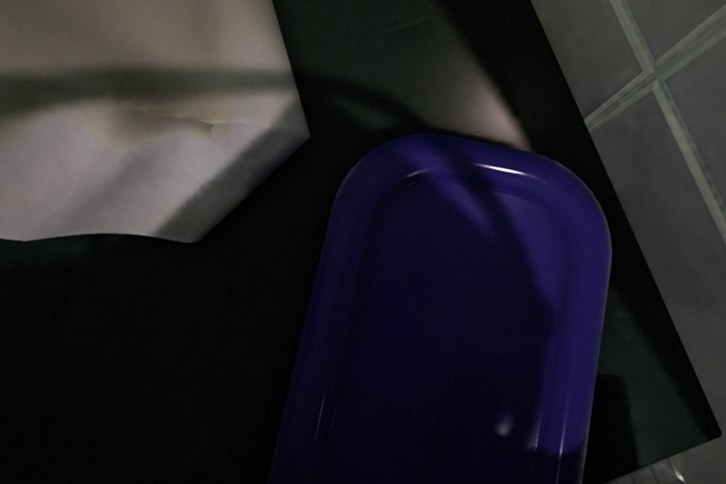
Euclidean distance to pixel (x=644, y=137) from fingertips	96 millimeters
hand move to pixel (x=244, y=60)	38 millimeters left; 92 millimeters up; 26 millimeters forward
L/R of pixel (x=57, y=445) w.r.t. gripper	Left
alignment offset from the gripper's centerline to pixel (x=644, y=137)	57 millimeters right; 74 millimeters up
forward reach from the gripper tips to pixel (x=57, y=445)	9 millimeters
